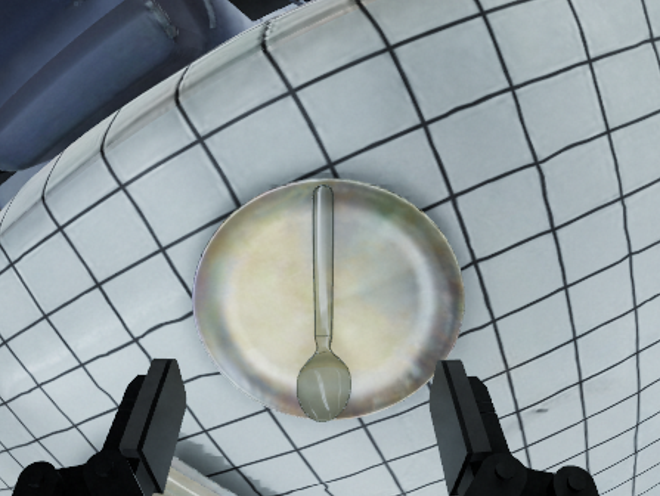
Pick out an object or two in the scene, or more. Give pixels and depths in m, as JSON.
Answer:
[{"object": "clear spoon", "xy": [316, 391], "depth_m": 0.240}]

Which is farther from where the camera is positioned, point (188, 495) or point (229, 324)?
point (188, 495)

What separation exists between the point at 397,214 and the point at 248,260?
0.075 metres

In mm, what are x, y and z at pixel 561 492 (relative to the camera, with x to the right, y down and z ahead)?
(55, 56, 86)

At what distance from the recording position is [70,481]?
9.0 cm

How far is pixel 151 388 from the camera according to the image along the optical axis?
116 mm

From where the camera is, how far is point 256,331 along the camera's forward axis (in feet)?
0.762

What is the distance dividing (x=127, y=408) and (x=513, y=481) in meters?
0.104

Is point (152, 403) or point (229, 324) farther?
point (229, 324)

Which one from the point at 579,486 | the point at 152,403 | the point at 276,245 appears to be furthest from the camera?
the point at 276,245

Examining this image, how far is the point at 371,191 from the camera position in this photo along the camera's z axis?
0.652 ft

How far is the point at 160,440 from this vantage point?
11.1 cm

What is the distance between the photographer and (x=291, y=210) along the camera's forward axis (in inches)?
8.21

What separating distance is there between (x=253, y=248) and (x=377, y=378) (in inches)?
3.95

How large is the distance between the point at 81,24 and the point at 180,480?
1.223 feet

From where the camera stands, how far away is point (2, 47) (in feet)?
0.887

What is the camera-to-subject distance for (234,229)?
0.207m

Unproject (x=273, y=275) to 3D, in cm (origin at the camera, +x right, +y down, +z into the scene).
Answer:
(-2.8, 1.3, 22.1)
